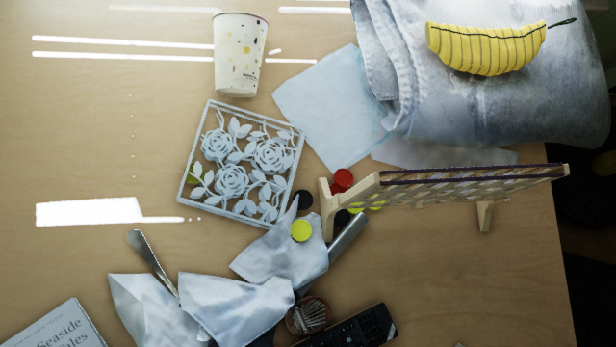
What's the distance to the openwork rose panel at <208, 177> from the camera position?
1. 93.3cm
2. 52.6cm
1.
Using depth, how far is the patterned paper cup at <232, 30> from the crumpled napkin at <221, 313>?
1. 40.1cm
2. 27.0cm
1.
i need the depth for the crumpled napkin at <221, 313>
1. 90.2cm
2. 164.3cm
1.
